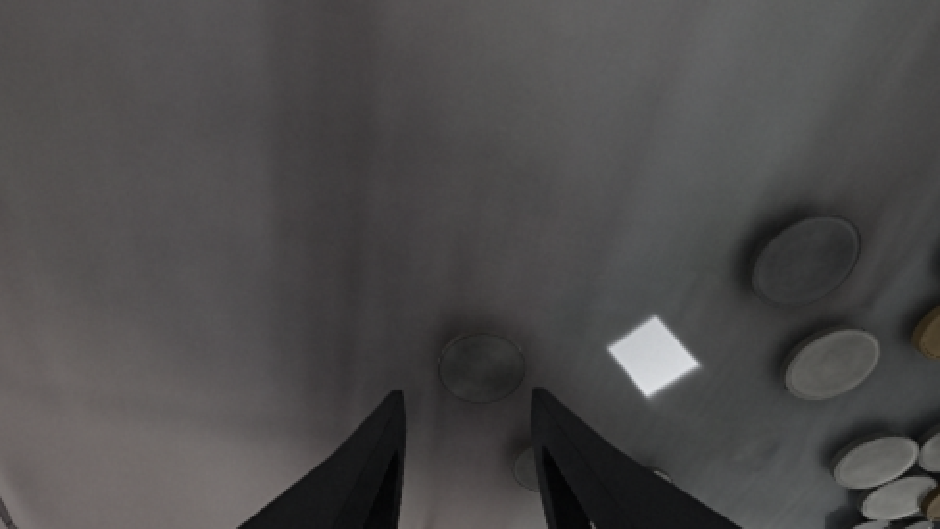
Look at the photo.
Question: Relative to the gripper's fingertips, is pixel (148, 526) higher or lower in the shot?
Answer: lower

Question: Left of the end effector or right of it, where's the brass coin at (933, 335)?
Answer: right

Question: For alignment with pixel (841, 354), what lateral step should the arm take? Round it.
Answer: right by 10 centimetres

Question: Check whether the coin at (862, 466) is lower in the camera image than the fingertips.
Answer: yes

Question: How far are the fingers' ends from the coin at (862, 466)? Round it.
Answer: 14 centimetres

